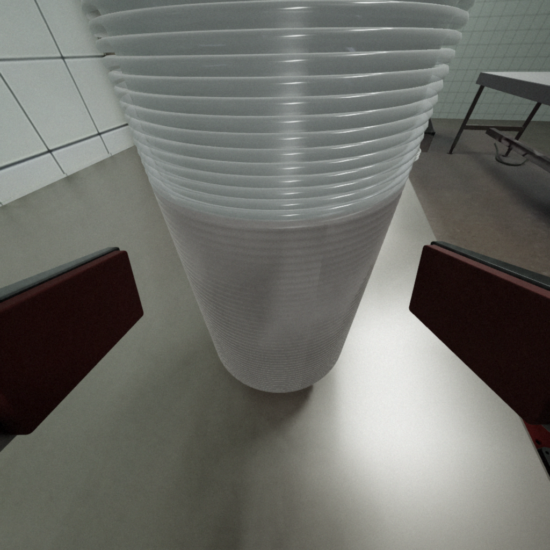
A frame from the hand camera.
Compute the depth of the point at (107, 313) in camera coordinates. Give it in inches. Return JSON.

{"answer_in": 2.5}

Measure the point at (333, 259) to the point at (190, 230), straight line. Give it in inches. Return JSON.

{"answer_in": 2.0}

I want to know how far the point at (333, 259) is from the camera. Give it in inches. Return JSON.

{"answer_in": 3.2}

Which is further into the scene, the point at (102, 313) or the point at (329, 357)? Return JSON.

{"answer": "point at (329, 357)"}

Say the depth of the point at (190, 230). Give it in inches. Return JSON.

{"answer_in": 3.1}

